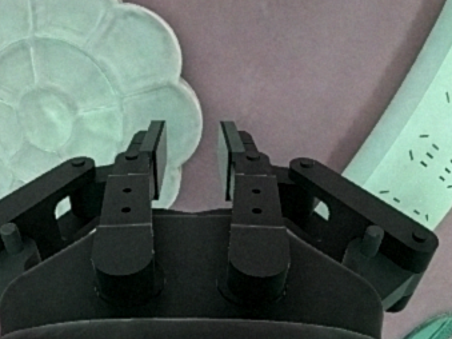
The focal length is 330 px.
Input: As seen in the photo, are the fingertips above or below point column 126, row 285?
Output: The fingertips appear above point column 126, row 285 in the photo.
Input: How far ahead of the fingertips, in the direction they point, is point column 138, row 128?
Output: 3.3cm from the fingertips.
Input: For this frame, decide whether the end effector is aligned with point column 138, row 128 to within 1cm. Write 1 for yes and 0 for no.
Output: 0
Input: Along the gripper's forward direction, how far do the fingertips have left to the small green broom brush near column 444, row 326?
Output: That'd be 2.5cm.
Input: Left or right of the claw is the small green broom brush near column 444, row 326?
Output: right
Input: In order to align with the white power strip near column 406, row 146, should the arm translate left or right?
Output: That's right.
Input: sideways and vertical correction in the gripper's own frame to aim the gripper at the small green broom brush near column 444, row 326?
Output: Shift 31.9cm right and 26.9cm down.
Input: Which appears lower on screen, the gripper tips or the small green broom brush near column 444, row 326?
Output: In the image, the small green broom brush near column 444, row 326 appears lower than the gripper tips.
